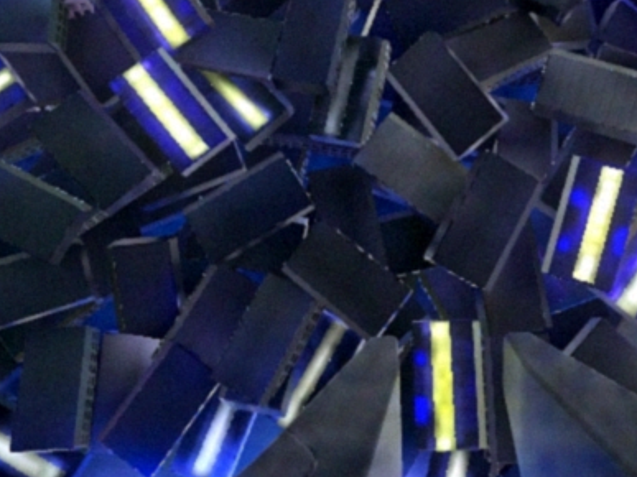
Give the true size of the loose connector housing at <437, 384> along its longest axis.
1: 1.0 cm
2: 0.2 cm
3: 2.2 cm
4: 0.5 cm
3
Compared to 3 cm, is the loose connector housing at <437, 384> wider?
1: Yes
2: No
2
Range to the loose connector housing at <437, 384>?
1: 16.1 cm
2: 32.2 cm
3: 11.4 cm
4: 22.8 cm
3
